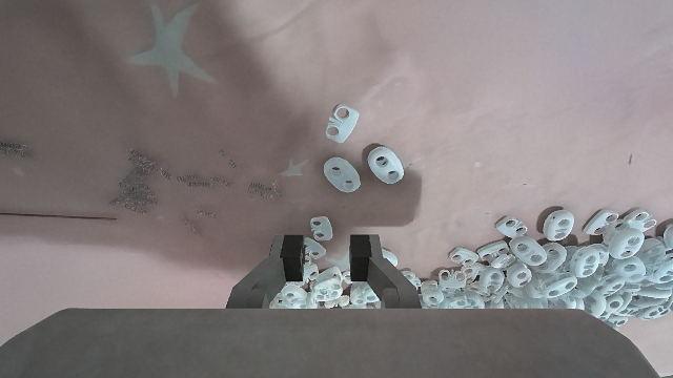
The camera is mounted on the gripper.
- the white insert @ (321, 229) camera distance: 6.6 in
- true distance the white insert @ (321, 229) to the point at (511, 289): 5.3 in
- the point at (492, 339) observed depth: 3.5 in
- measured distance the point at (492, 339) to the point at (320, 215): 4.0 in
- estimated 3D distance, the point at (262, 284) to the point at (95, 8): 5.0 in
